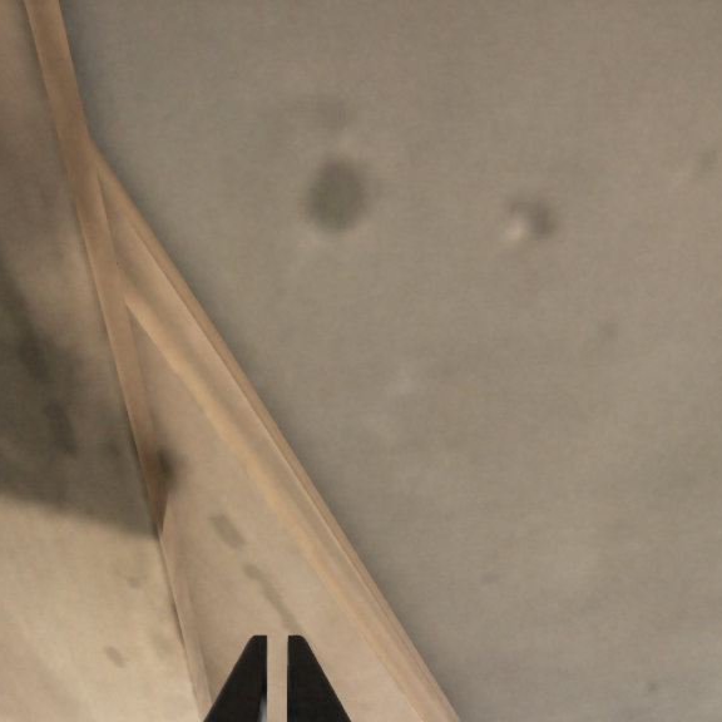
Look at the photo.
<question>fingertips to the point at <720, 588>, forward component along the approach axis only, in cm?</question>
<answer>4.5 cm in the pointing direction.</answer>
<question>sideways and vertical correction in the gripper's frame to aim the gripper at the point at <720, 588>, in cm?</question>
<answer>Shift 13.3 cm to the right and 2.0 cm down.</answer>
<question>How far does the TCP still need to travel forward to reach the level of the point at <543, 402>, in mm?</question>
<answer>About 27 mm.</answer>
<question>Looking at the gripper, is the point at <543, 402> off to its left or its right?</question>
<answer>Right for the point at <543, 402>.</answer>
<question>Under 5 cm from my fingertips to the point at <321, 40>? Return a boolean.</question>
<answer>False</answer>
